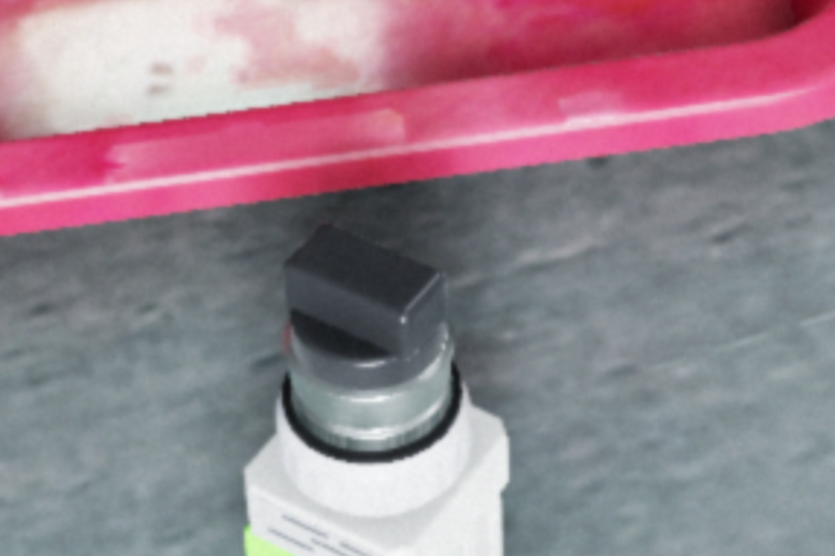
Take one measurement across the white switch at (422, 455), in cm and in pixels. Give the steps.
Physical span ≈ 3.6 cm
Edge pixels: (265, 446), (508, 460)
Apparent span = √((508 − 265)² + (460 − 446)²) = 243 px
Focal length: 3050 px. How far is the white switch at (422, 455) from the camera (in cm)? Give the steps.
Depth = focal length × physical span ÷ apparent span = 3050 × 3.6 ÷ 243 = 45.2 cm
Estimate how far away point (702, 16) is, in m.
0.545
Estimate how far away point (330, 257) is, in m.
0.425
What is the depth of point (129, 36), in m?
0.558
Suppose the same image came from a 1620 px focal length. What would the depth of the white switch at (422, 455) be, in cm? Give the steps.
Depth = focal length × physical span ÷ apparent span = 1620 × 3.6 ÷ 243 = 24.0 cm
